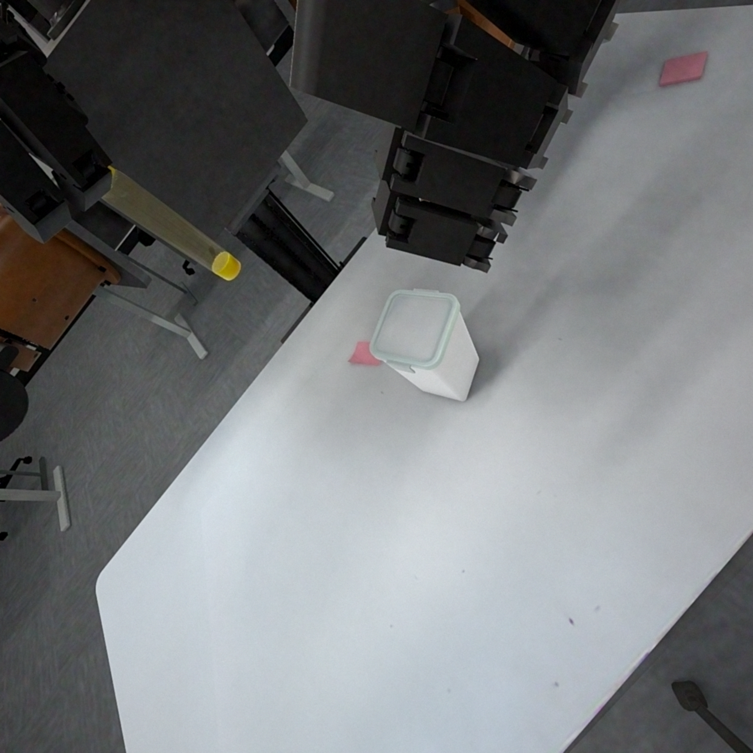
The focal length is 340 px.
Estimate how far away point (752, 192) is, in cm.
46.0
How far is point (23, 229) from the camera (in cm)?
21.0
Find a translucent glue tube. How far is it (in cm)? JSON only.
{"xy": [143, 207], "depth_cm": 24.7}
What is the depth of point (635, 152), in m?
0.554
